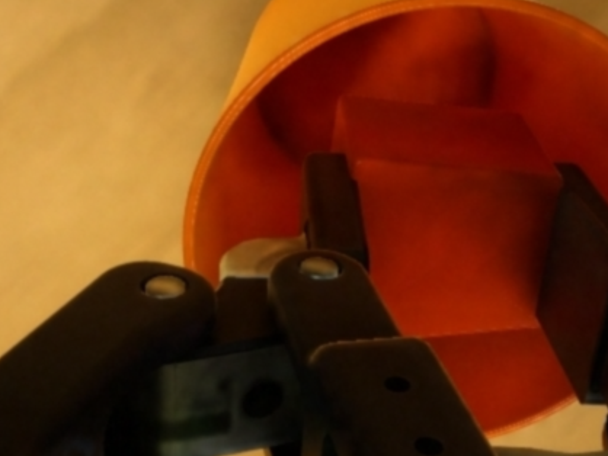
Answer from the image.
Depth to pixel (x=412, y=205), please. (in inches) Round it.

~6 inches.

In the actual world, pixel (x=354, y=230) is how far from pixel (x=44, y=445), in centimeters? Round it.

~6 centimeters.

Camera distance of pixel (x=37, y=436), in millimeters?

~91 millimeters.

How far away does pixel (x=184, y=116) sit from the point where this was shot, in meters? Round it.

~0.24 meters.

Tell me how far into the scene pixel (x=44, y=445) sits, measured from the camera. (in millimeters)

~92 millimeters.

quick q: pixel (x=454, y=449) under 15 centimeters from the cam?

Yes.

